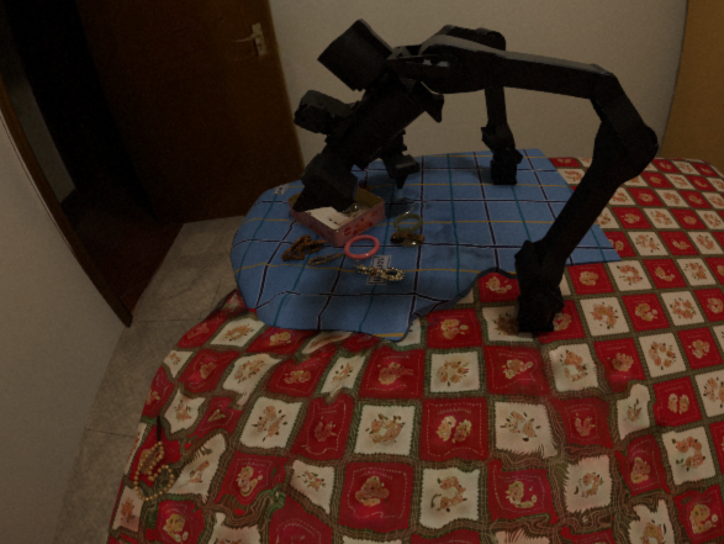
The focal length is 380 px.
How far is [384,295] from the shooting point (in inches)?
27.03

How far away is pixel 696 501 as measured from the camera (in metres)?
0.322

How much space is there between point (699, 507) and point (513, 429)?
0.337 metres

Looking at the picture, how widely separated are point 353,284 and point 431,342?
0.204m

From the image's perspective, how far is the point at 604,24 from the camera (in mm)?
1416

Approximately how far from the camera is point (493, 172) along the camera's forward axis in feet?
2.997

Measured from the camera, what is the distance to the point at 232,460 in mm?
497

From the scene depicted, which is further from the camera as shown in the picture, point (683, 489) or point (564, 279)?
point (564, 279)

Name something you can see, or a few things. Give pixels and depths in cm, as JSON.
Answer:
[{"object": "brown wooden bead string", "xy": [306, 242], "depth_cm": 82.2}]

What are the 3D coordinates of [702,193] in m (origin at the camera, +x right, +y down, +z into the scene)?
(1.044, -0.239, 0.814)

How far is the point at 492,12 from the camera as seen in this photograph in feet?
4.827

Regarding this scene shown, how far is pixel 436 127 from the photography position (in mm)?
1930

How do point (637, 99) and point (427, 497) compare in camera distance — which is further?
point (637, 99)

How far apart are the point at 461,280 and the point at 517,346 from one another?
0.171 m

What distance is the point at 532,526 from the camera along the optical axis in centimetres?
37.7

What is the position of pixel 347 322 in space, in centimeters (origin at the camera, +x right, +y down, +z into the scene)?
(-2.7, 9.1, 67.7)

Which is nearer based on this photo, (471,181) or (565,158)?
(471,181)

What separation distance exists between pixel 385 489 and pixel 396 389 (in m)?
0.158
